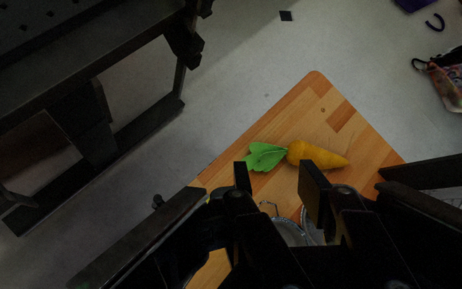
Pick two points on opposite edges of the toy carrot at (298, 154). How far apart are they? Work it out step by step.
Actual span ~ 14.1 cm
Edge pixels: (243, 157), (333, 153)
Span in the image = sqrt((333 - 243)**2 + (157 - 153)**2) = 90 px
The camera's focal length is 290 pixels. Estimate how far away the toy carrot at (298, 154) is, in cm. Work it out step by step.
Distance from the camera = focal length * actual span / span in the image = 290 * 14.1 / 90 = 45.4 cm
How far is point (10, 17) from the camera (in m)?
0.250
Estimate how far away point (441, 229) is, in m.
0.100
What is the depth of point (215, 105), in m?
1.076
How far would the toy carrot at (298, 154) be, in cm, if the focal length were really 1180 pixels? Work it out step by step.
Distance from the camera = focal length * actual span / span in the image = 1180 * 14.1 / 90 = 184.9 cm
